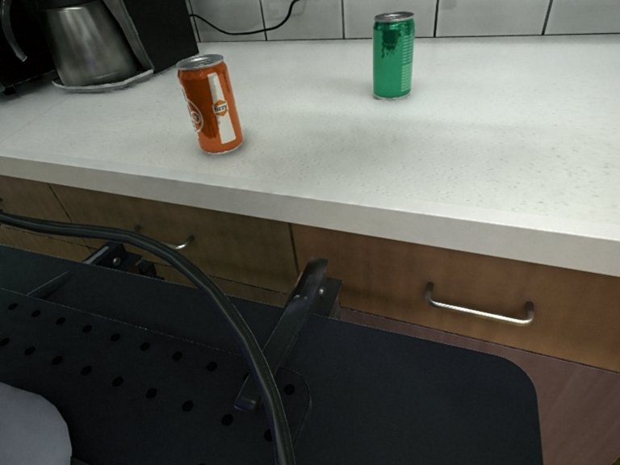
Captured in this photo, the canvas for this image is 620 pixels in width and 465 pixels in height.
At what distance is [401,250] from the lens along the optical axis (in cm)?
41.7

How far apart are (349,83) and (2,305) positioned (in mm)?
550

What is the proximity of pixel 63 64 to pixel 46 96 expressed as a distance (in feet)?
0.297

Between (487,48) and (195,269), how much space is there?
74.4cm

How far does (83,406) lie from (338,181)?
0.940 feet

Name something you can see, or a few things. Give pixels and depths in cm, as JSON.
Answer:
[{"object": "green soda can", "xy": [397, 62], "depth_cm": 52.0}, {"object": "orange can", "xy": [213, 115], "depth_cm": 44.1}]

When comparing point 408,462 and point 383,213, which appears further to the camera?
point 383,213

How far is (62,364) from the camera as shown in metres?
0.240

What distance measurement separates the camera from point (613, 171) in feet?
1.182

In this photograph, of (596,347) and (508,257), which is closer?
(508,257)

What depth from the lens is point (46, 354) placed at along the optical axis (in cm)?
24.8

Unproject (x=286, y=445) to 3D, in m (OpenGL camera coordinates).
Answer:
(-0.009, -0.084, -0.149)

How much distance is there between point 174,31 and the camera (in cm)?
82.0

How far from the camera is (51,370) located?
9.37 inches

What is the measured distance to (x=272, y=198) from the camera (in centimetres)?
40.0

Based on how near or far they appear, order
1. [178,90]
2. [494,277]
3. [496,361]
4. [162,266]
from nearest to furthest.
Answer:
[496,361] → [494,277] → [162,266] → [178,90]

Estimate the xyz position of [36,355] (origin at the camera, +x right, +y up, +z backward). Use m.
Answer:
(-0.179, -0.081, -0.248)

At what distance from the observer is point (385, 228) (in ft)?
1.207
